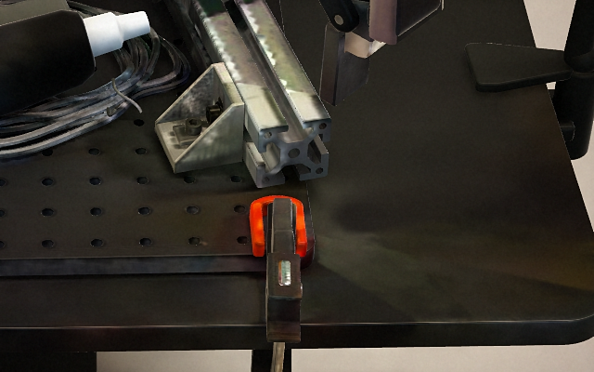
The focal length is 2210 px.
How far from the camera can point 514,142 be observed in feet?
4.074

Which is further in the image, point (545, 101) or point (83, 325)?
point (545, 101)

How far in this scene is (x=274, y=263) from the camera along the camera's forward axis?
1.086 m

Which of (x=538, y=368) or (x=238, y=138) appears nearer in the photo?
(x=238, y=138)

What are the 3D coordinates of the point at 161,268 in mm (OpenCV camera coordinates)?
(-70, 42, 1140)

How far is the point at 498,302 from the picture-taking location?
1138mm

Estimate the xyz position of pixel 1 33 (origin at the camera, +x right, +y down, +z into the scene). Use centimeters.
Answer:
(-15.8, -8.1, 118.1)

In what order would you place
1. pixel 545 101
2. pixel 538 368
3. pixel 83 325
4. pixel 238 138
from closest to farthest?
pixel 83 325 → pixel 238 138 → pixel 545 101 → pixel 538 368

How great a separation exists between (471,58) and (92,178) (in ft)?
0.817

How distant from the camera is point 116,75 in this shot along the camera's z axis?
125.1 centimetres

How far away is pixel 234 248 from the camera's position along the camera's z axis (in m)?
1.142

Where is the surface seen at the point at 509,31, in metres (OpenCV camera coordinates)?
(0.127, -0.093, 1.325)

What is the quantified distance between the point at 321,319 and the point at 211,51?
18.4 cm

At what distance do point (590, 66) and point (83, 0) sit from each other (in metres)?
0.300

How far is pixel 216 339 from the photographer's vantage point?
1.119 metres

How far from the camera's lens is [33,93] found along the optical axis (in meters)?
1.190

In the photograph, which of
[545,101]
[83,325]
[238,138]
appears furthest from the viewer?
[545,101]

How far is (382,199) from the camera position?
47.13 inches

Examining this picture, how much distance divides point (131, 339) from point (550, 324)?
21.4 cm

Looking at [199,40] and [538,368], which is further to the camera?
[538,368]

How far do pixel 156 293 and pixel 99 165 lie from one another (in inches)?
3.74

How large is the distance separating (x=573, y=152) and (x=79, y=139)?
308 mm

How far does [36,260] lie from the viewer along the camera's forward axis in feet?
3.705
